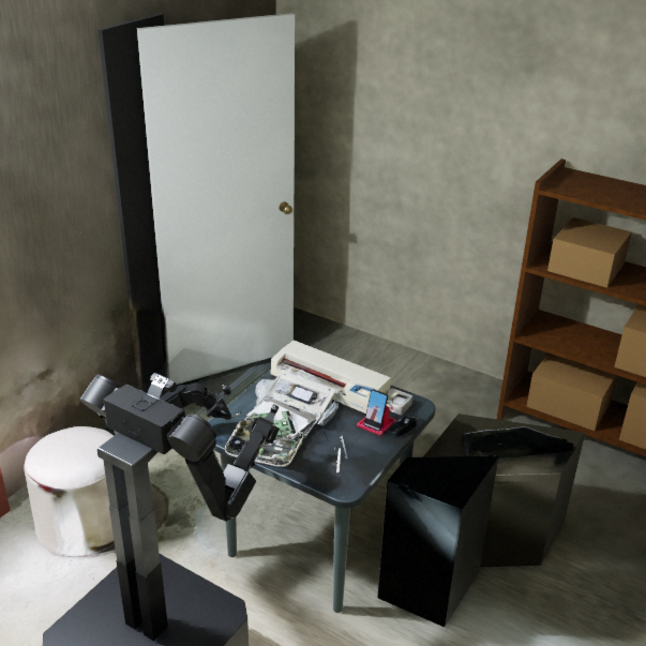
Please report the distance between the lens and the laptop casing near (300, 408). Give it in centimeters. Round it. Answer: 361
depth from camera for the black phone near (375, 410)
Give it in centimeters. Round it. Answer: 352
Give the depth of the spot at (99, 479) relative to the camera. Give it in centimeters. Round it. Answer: 372
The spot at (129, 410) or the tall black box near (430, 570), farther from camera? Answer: tall black box near (430, 570)
